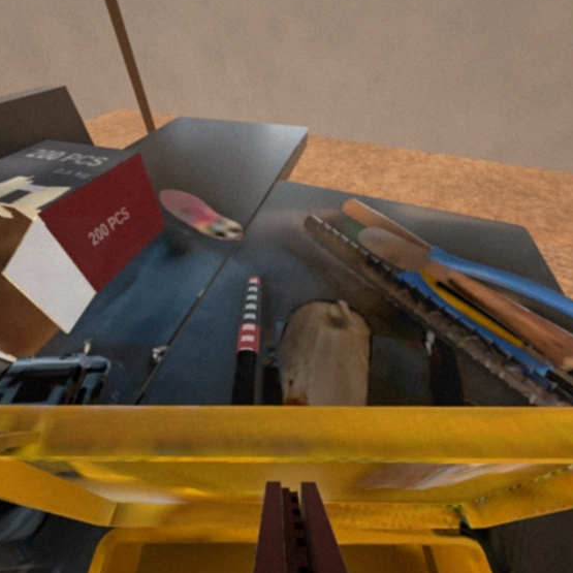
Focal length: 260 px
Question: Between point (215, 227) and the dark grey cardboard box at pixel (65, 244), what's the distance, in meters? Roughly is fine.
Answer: Around 0.16 meters.

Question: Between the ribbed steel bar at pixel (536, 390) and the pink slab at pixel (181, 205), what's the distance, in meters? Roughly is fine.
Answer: Around 0.41 meters.

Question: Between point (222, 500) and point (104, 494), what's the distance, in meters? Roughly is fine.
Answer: Around 0.05 meters.

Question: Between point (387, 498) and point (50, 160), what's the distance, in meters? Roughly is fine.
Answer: Around 0.41 meters.

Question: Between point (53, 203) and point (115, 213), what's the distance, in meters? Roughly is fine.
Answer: Around 0.06 meters.

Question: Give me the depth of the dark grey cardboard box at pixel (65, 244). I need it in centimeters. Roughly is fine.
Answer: Around 23 centimeters.

